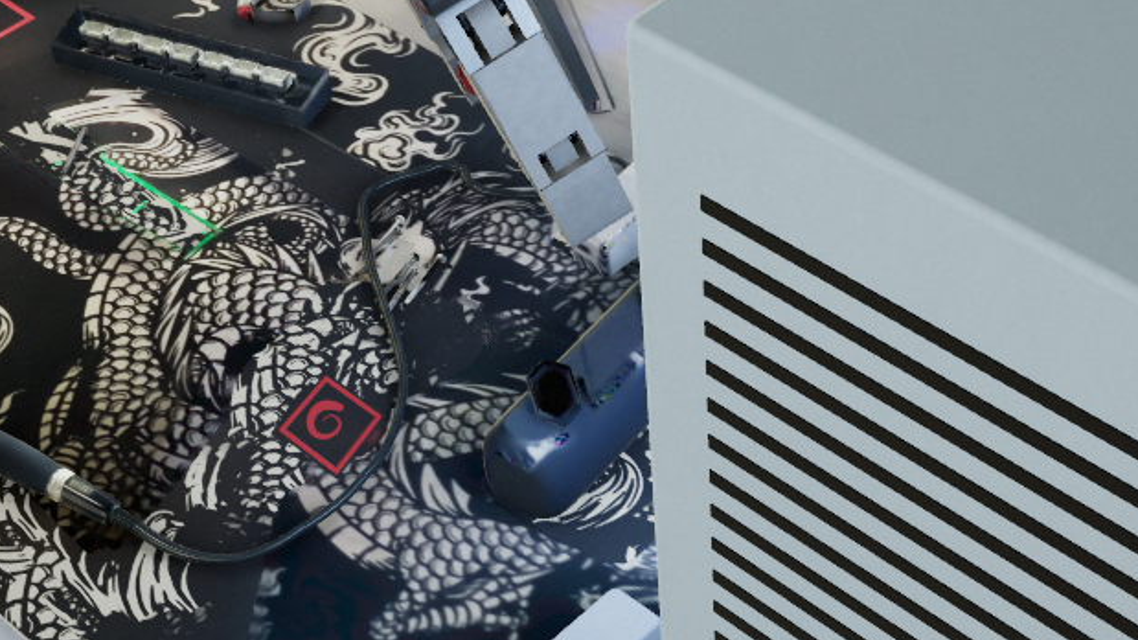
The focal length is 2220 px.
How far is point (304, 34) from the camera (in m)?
1.247
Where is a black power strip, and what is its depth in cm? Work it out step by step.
Location: (539, 468)
Edge pixels: (546, 360), (632, 441)
Size in the image = sqrt((632 - 546)**2 + (441 - 360)**2) = 118 px
Real size ~ 5.4 cm
Depth = focal length * real size / size in the image = 2220 * 5.4 / 118 = 101.6 cm
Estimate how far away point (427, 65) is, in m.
1.220
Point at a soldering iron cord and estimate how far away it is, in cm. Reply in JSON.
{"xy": [311, 523], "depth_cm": 97.9}
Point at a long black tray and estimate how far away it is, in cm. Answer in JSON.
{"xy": [232, 85], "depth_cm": 121.2}
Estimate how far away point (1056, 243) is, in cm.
45.7
